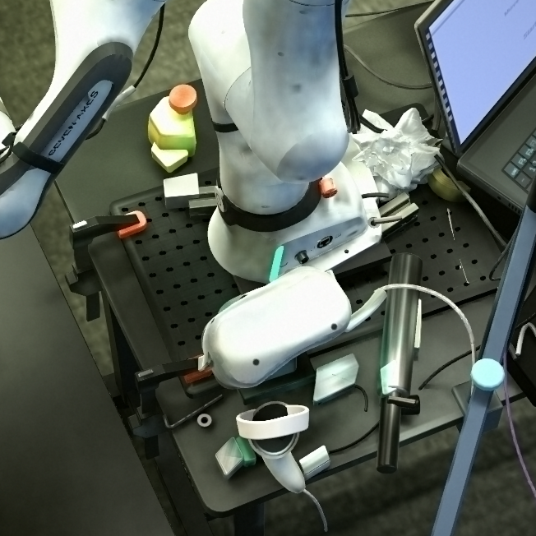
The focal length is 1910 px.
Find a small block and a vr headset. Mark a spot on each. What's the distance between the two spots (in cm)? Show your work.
Small block: at (238, 453), depth ≈ 233.8 cm
Vr headset: at (284, 325), depth ≈ 220.6 cm
Offset in the image plane ≈ 17.1 cm
Depth offset = 233.8 − 220.6 = 13.2 cm
Distance = √(offset in the image plane² + depth offset²) = √(17.1² + 13.2²) = 21.6 cm
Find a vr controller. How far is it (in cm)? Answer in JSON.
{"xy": [275, 436], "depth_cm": 219.3}
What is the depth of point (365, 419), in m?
2.39
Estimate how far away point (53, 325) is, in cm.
251.9
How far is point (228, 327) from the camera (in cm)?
219.5
